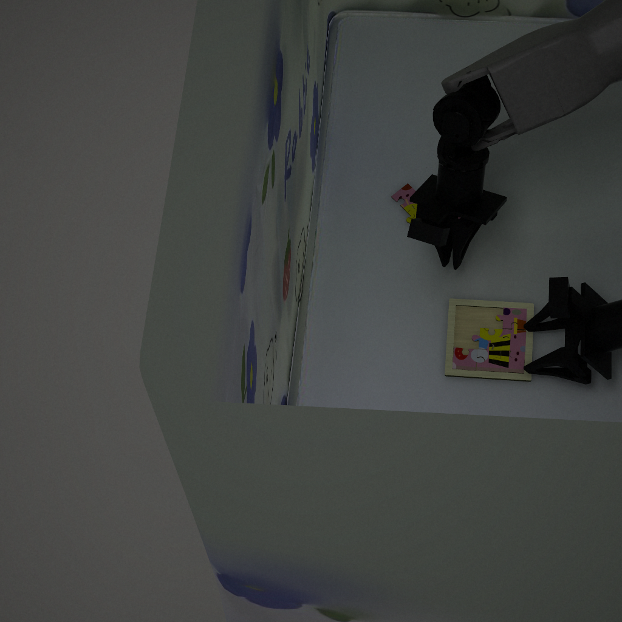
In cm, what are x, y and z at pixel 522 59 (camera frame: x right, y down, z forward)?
(24.4, -29.0, 202.3)

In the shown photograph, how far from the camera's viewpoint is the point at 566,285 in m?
2.058

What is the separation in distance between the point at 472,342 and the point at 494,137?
0.273m

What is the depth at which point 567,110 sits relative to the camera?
80.34 inches

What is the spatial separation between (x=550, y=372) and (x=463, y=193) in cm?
24.5

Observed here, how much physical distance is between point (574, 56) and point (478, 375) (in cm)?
41.4

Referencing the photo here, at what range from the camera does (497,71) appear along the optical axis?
6.673 ft

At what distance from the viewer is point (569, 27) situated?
2038 mm

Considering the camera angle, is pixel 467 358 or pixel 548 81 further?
pixel 467 358

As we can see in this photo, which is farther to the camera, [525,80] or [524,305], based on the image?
[524,305]

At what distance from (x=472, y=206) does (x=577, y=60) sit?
0.743ft

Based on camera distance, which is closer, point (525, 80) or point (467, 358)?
point (525, 80)

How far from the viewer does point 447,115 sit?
205.6 cm

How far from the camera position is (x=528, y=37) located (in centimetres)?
207.5

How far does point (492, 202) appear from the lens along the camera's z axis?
2.148m

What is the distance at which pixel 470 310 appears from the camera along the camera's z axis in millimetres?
2218

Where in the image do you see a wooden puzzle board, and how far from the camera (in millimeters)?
(463, 316), 2214 millimeters

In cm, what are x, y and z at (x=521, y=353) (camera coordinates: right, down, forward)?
(26.2, 5.3, 218.2)
